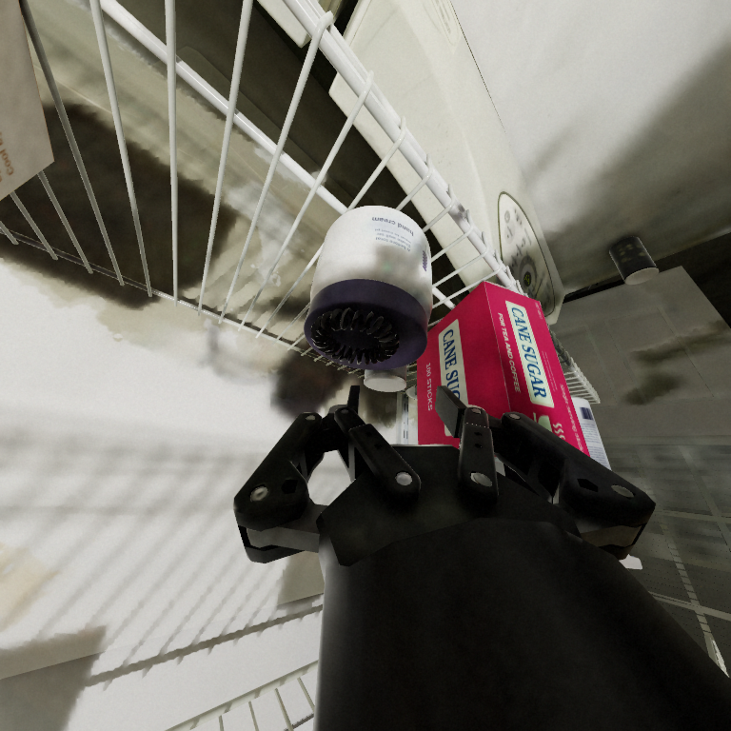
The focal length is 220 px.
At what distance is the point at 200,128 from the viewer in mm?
404

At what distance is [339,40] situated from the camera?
0.341ft

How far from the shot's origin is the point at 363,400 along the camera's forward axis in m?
0.47

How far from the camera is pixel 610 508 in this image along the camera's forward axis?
0.232 ft

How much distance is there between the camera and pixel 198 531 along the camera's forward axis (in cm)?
25.5

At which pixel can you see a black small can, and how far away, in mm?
[635,254], 415 mm

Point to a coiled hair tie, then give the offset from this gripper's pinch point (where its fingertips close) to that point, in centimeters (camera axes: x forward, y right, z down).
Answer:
(386, 350), offset (-4.3, -1.2, -3.1)

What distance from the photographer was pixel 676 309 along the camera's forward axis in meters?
1.16

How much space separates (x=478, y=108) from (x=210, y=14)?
2.484 feet

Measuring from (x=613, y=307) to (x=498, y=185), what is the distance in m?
1.68

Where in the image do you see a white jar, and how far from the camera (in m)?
(401, 264), 0.127 m

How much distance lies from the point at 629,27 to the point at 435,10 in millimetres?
222

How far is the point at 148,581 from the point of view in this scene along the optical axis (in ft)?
0.73

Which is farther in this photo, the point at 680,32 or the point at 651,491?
the point at 651,491

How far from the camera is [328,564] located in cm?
6.0

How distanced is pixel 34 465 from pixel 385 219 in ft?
1.23

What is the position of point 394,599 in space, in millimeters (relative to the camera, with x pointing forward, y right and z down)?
(35, 5, 38)

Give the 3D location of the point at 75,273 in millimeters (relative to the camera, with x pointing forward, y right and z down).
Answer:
(251, -338, -107)

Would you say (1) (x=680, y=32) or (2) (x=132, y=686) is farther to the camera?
(1) (x=680, y=32)

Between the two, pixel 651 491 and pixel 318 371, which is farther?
pixel 651 491
